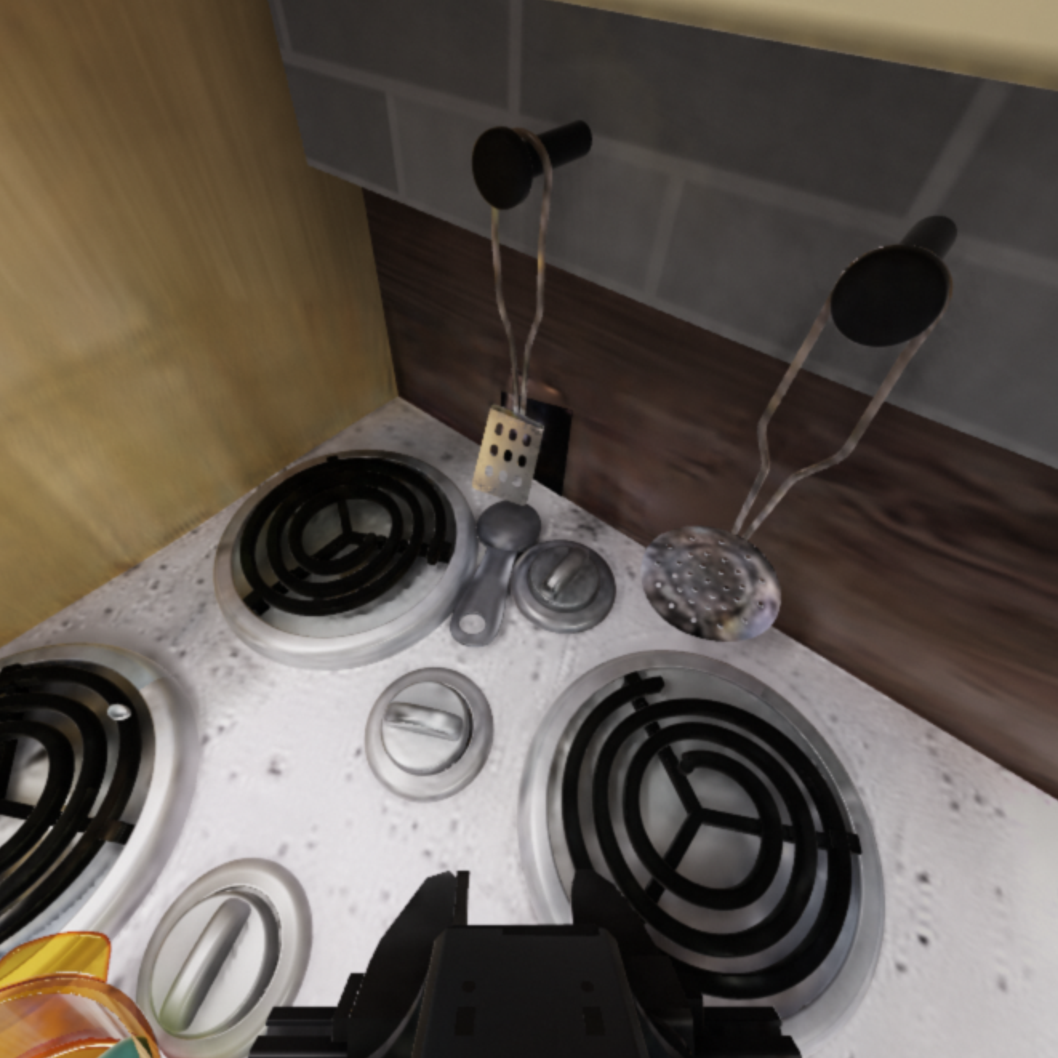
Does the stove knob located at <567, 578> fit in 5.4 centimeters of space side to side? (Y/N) Y.
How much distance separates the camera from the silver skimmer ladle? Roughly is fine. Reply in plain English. The estimated depth of the silver skimmer ladle from the camera is 18 centimeters.
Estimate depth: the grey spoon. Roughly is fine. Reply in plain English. Along the camera's viewing axis, the grey spoon is 28 centimeters out.
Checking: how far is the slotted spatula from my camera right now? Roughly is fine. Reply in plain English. Looking through the camera, the slotted spatula is about 22 centimeters away.
